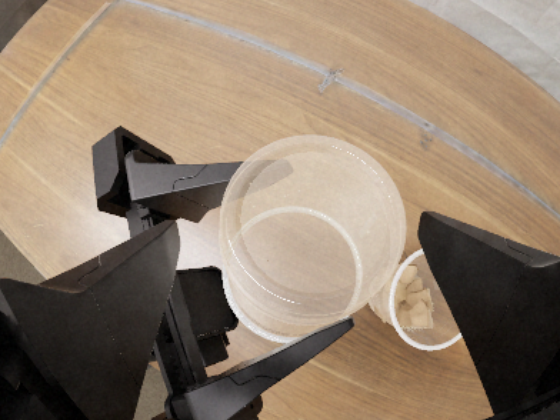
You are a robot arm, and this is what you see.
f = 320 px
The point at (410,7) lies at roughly 19.1 inches from the camera.
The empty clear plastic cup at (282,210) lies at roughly 4.0 inches from the camera.
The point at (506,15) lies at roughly 15.3 inches from the camera.
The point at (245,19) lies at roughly 18.2 inches from the camera.
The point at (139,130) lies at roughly 16.2 inches from the camera.
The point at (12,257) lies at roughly 46.9 inches from the camera.
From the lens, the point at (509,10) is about 14.9 inches away.
